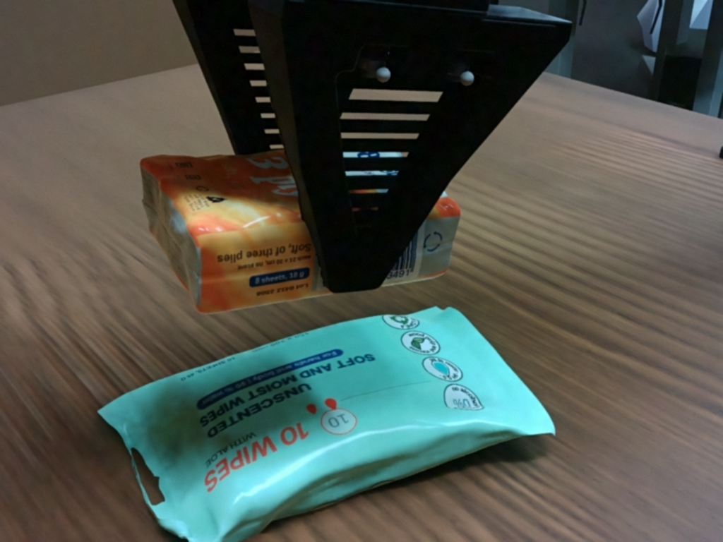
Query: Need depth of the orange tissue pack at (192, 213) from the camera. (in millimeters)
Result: roughly 202 mm
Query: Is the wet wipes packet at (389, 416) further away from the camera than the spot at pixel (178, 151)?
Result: nope
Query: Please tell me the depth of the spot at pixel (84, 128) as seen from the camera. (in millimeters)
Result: roughly 529 mm
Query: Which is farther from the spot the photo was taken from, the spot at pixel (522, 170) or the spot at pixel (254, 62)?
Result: the spot at pixel (522, 170)
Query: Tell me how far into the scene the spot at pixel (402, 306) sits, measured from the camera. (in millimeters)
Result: roughly 344 mm
